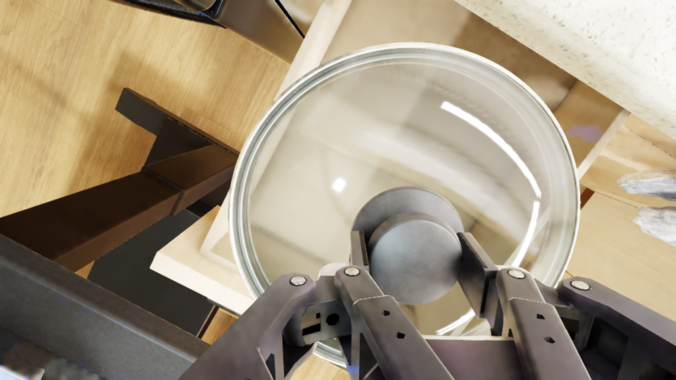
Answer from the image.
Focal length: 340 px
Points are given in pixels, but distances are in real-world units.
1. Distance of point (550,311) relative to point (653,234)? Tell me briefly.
48.6 cm
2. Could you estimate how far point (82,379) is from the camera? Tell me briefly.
Its depth is about 28.3 cm.
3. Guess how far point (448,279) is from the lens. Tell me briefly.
Roughly 15.0 cm.
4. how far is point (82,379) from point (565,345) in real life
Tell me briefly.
Around 35.3 cm.
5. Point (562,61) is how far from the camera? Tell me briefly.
I'd say 22.3 cm.
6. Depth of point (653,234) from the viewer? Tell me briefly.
It's 43.6 cm away.
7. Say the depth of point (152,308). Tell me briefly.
I'd say 100.9 cm.
